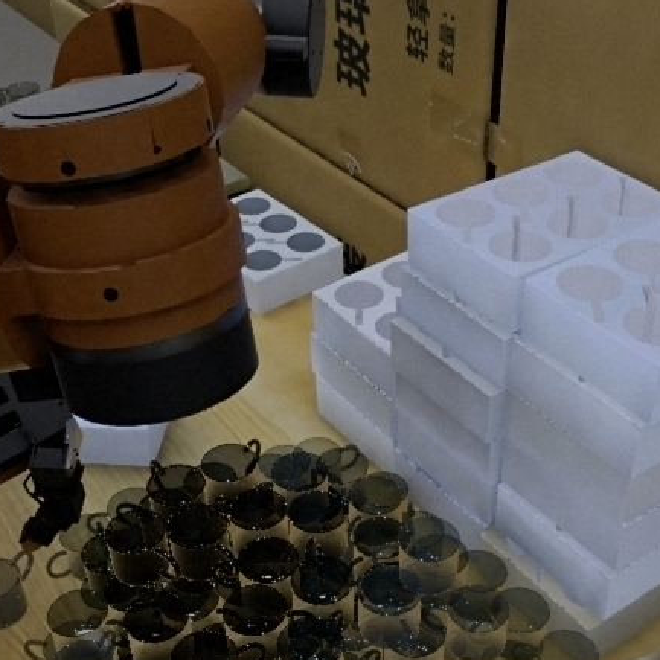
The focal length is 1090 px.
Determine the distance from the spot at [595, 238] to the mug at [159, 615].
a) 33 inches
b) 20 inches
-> b
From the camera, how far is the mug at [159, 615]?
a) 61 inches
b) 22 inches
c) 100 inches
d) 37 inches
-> d
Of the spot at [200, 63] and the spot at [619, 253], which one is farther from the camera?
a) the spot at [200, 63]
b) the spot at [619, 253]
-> b
